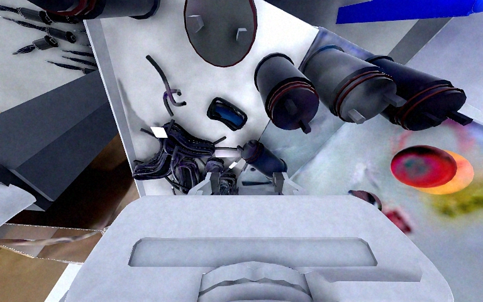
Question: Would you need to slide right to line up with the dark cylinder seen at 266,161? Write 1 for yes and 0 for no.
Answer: 1

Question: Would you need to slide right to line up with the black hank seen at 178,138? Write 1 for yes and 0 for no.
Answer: 0

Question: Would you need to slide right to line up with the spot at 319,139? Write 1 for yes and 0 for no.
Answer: 1

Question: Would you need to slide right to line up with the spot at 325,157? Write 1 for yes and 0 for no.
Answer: 1

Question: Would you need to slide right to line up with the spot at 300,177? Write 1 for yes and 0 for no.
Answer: 1

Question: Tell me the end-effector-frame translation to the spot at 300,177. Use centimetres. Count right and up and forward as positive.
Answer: (11.5, -7.2, 9.0)

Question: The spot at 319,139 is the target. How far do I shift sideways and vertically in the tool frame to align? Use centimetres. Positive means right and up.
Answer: (12.8, 1.4)

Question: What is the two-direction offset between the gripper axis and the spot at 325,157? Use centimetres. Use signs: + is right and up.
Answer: (13.6, -1.2)

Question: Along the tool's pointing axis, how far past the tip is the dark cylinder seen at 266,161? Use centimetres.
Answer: 4.9

